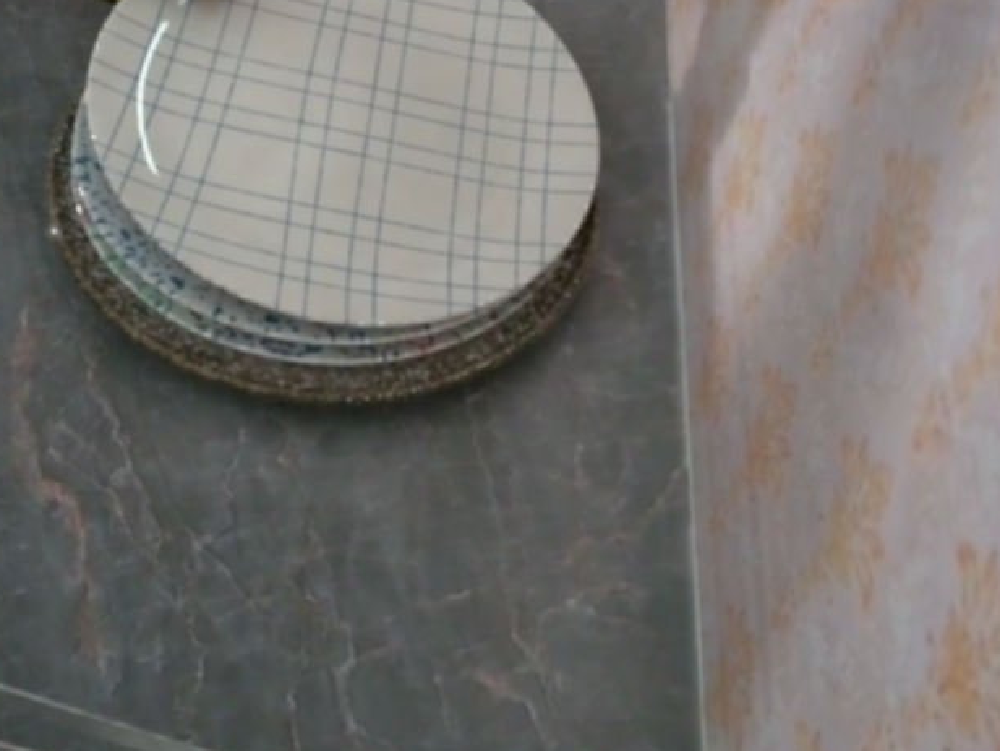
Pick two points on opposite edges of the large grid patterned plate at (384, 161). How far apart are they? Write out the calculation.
True size ≈ 25.1 cm
Edges: (97, 42), (588, 205)
Apparent size = √((588 - 97)² + (205 - 42)²) = 517 px
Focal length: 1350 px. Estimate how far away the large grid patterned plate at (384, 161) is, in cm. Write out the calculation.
Distance = focal length × true size / apparent size = 1350 × 25.1 / 517 = 65.5 cm
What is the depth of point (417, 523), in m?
0.583
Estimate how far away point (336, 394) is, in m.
0.590
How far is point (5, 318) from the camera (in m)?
0.625
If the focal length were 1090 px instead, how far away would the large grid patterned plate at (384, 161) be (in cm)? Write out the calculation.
Distance = focal length × true size / apparent size = 1090 × 25.1 / 517 = 52.9 cm
